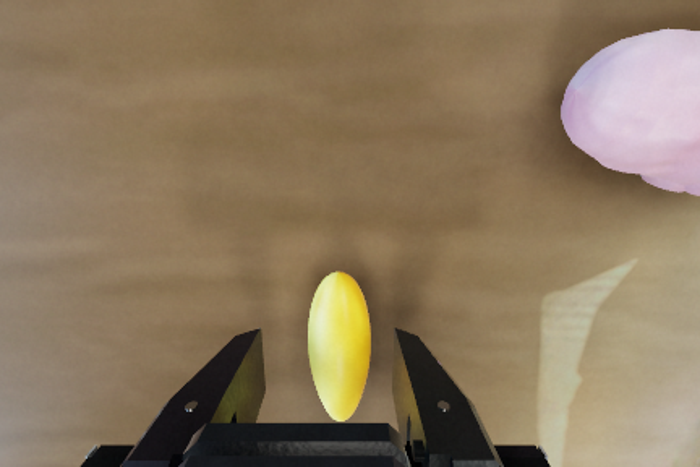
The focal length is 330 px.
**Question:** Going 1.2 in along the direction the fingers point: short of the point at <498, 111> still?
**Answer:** no

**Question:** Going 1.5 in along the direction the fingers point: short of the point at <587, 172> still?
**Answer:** no

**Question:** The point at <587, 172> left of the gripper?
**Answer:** no

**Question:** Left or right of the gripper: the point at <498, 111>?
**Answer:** Hmm, right.

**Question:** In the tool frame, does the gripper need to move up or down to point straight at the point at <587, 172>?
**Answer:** Move the gripper up.

